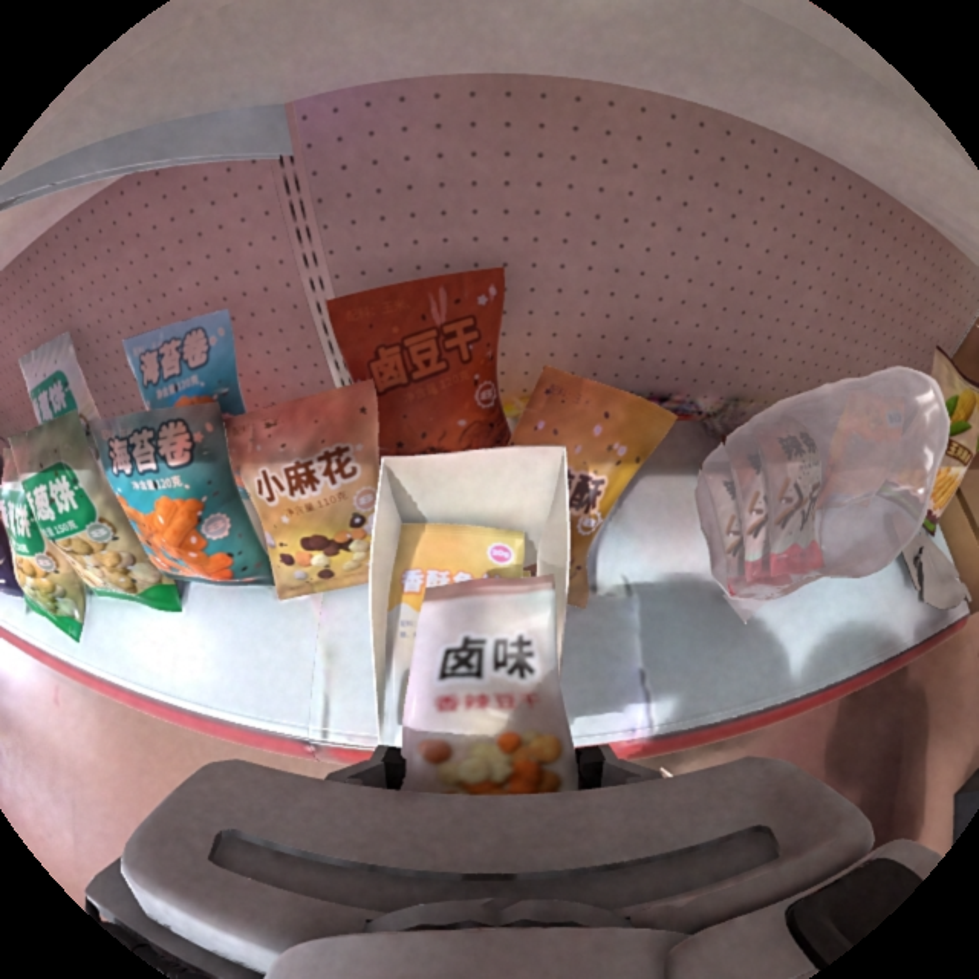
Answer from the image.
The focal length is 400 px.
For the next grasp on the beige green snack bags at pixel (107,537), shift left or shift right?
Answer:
left
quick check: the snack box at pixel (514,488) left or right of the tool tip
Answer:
right
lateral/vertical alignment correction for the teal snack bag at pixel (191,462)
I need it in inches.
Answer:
8.4 left; 5.8 up
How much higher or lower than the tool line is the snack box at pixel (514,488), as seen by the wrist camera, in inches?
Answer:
5.2 up
